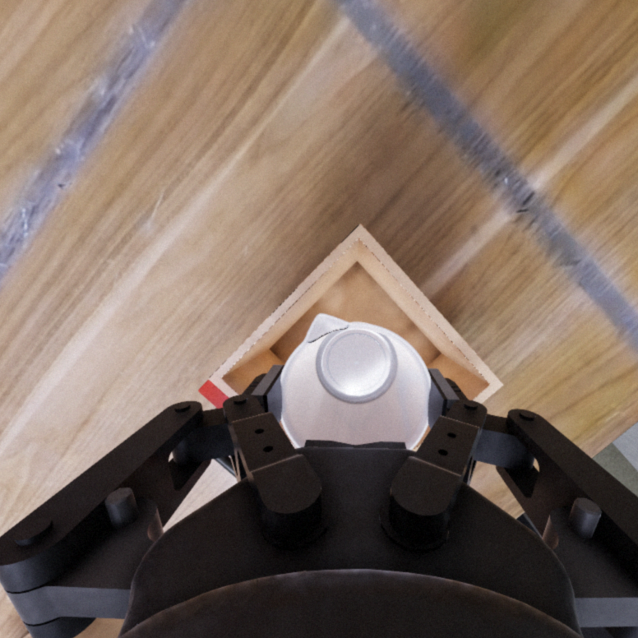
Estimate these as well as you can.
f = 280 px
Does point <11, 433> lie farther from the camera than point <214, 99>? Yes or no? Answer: yes
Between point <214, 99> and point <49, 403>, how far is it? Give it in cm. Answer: around 28.0cm
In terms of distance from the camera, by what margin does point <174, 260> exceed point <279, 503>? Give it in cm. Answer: around 19.8cm
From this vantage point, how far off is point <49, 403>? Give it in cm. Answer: around 27.4cm
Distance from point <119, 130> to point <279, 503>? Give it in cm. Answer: around 28.8cm
